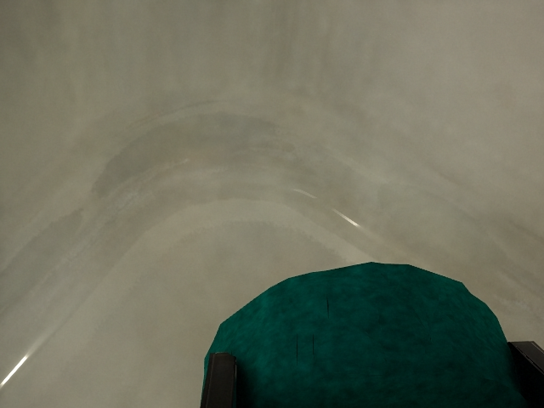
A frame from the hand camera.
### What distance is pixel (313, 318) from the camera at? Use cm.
Approximately 14.6cm.

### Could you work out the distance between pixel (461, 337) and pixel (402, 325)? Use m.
I'd say 0.015m.

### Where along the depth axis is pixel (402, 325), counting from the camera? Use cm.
The camera is 14.1cm from pixel (402, 325).

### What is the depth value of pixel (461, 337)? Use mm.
142mm.

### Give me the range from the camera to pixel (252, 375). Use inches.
The camera is 5.6in from pixel (252, 375).

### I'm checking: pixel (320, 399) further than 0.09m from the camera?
yes

